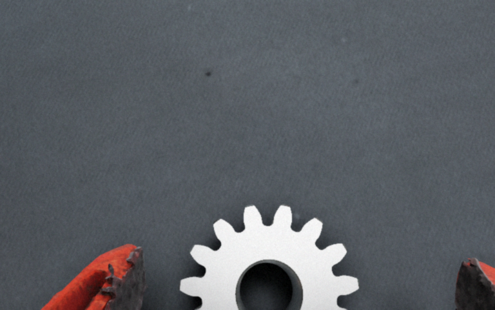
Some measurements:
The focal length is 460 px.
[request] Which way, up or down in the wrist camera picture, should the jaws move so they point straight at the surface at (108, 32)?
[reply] up
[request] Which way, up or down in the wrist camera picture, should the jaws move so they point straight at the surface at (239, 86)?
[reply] up
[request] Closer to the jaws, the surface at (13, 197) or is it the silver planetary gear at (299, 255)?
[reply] the silver planetary gear at (299, 255)
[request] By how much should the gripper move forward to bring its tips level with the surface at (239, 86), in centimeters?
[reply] roughly 6.4 centimeters
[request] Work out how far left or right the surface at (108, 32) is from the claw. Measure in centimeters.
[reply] left 5.9 centimeters
